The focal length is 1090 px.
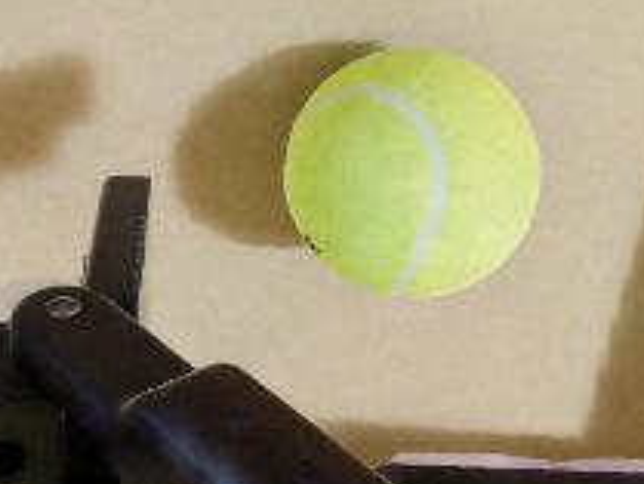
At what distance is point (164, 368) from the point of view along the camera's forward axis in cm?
10.7

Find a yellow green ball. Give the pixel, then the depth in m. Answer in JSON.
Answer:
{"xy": [374, 168], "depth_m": 0.266}

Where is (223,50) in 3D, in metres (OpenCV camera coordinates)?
(-0.028, -0.055, 0.309)

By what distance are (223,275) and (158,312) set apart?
2.6 centimetres

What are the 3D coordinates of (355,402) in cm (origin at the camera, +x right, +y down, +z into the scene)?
(1.1, 5.5, 38.5)

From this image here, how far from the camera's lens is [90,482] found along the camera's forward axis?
121 mm

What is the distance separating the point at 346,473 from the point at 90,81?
24.2cm

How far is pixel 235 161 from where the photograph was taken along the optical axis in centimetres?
32.9

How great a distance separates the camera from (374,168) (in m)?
0.27

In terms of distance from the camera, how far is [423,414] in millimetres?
390

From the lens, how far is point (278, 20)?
0.30 metres

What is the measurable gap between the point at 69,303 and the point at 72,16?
20.3cm

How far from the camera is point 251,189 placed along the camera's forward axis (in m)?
0.34

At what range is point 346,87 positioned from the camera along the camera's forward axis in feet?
0.91
